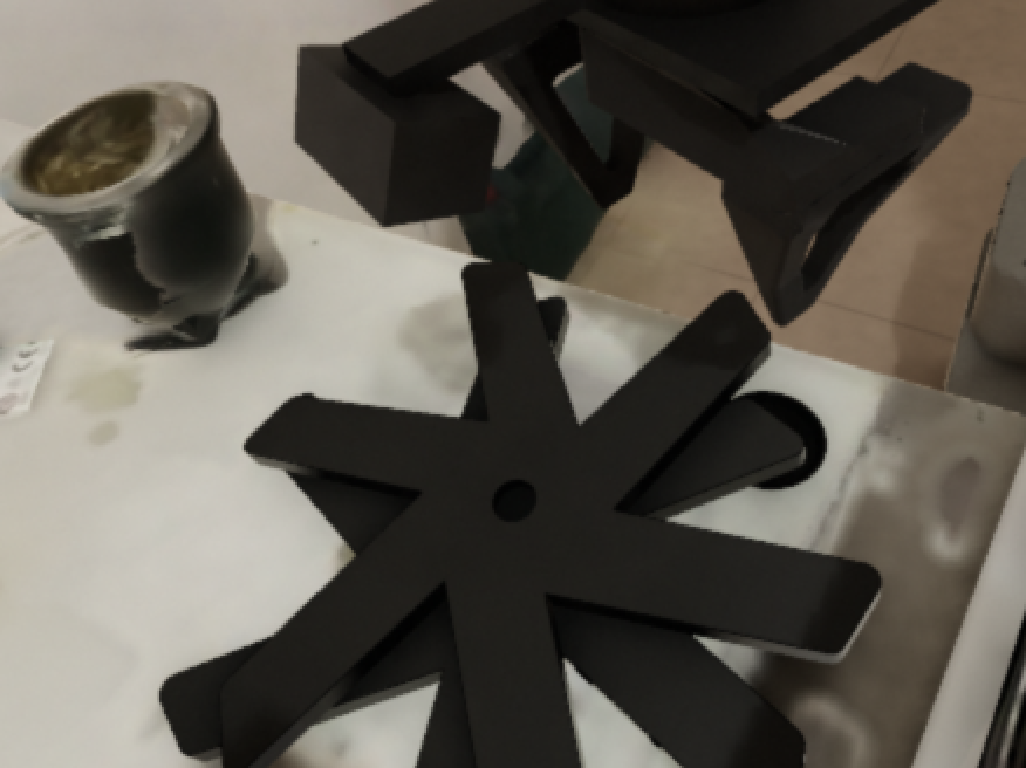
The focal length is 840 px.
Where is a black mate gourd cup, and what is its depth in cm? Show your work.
Pixel: (101, 169)
Edge pixels: (72, 107), (238, 293)
Span in the image = sqrt((238 - 72)**2 + (293 - 107)**2) = 249 px
True span ~ 11.7 cm
Depth = focal length * true span / span in the image = 840 * 11.7 / 249 = 39.5 cm
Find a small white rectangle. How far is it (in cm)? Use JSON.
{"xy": [19, 373], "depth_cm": 43.9}
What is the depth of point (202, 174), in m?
0.38
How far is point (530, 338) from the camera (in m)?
0.35
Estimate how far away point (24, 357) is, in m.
0.45
